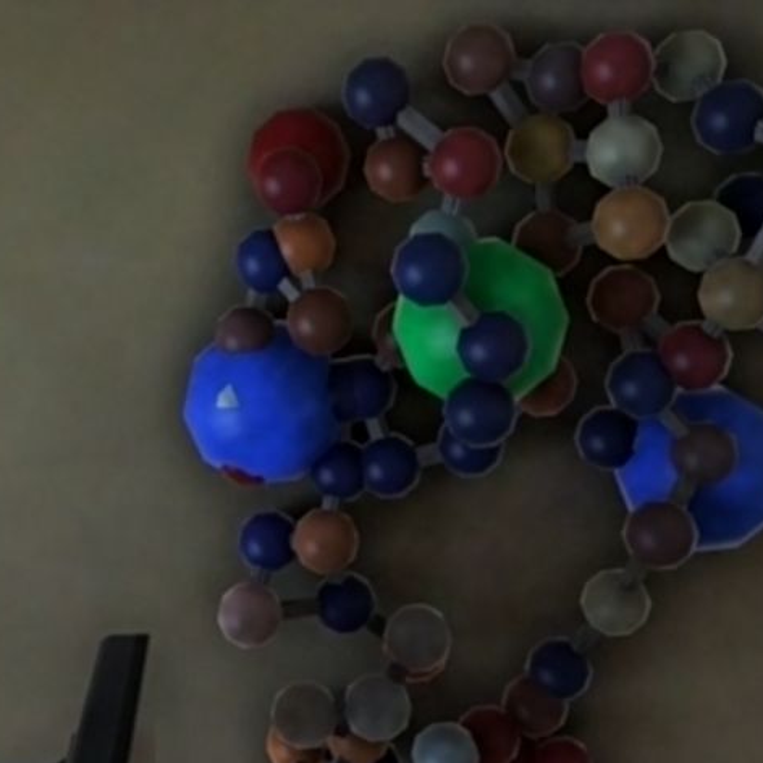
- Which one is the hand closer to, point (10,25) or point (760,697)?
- Of point (10,25) and point (760,697), the one the claw is nearest to is point (760,697).
